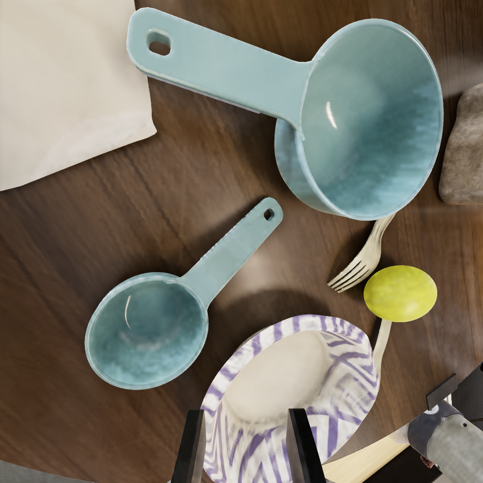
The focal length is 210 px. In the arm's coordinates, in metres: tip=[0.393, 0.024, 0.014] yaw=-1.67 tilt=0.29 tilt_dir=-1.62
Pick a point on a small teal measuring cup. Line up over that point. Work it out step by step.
Small teal measuring cup: at (125, 335)
Going straight down, the gripper lands at: (227, 363)
Offset right in the picture ≈ -0.061 m
Offset up in the picture ≈ 0.016 m
Picture right, in the arm's axes = (cos(yaw), sin(yaw)) = (cos(-1.67), sin(-1.67)) = (-0.099, -0.995)
Picture up, in the arm's axes = (-sin(yaw), cos(yaw)) = (0.995, -0.099)
Move = offset right × picture right + offset up × picture up = -0.061 × (-0.099, -0.995) + 0.016 × (0.995, -0.099) = (0.022, 0.059) m
New position = tip + move = (0.393, 0.024) + (0.022, 0.059) = (0.415, 0.083) m
Distance to move = √(0.022² + 0.059²) = 0.063 m
Lined up already (within 0.02 m)? 0.063 ≥ 0.02, so no
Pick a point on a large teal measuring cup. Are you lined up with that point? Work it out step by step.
Large teal measuring cup: at (383, 154)
Going straight down, the gripper lands at: (227, 363)
Offset right in the picture ≈ 0.114 m
Offset up in the picture ≈ 0.130 m
Picture right, in the arm's axes = (cos(yaw), sin(yaw)) = (cos(-1.67), sin(-1.67)) = (-0.099, -0.995)
Picture up, in the arm's axes = (-sin(yaw), cos(yaw)) = (0.995, -0.099)
Move = offset right × picture right + offset up × picture up = 0.114 × (-0.099, -0.995) + 0.130 × (0.995, -0.099) = (0.118, -0.126) m
New position = tip + move = (0.393, 0.024) + (0.118, -0.126) = (0.511, -0.102) m
Distance to move = √(0.118² + (-0.126)²) = 0.173 m
Lined up (within 0.02 m)? 0.173 ≥ 0.02, so no
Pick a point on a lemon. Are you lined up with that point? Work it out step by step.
Lemon: at (399, 303)
Going straight down, the gripper lands at: (227, 363)
Offset right in the picture ≈ 0.131 m
Offset up in the picture ≈ 0.022 m
Picture right, in the arm's axes = (cos(yaw), sin(yaw)) = (cos(-1.67), sin(-1.67)) = (-0.099, -0.995)
Picture up, in the arm's axes = (-sin(yaw), cos(yaw)) = (0.995, -0.099)
Move = offset right × picture right + offset up × picture up = 0.131 × (-0.099, -0.995) + 0.022 × (0.995, -0.099) = (0.009, -0.133) m
New position = tip + move = (0.393, 0.024) + (0.009, -0.133) = (0.402, -0.109) m
Distance to move = √(0.009² + (-0.133)²) = 0.133 m
Lined up (within 0.02 m)? 0.133 ≥ 0.02, so no
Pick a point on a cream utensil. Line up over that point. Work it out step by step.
Cream utensil: at (372, 250)
Going straight down, the gripper lands at: (227, 363)
Offset right in the picture ≈ 0.128 m
Offset up in the picture ≈ 0.058 m
Picture right, in the arm's axes = (cos(yaw), sin(yaw)) = (cos(-1.67), sin(-1.67)) = (-0.099, -0.995)
Picture up, in the arm's axes = (-sin(yaw), cos(yaw)) = (0.995, -0.099)
Move = offset right × picture right + offset up × picture up = 0.128 × (-0.099, -0.995) + 0.058 × (0.995, -0.099) = (0.045, -0.133) m
New position = tip + move = (0.393, 0.024) + (0.045, -0.133) = (0.438, -0.109) m
Distance to move = √(0.045² + (-0.133)²) = 0.140 m
Lined up already (within 0.02 m)? 0.140 ≥ 0.02, so no
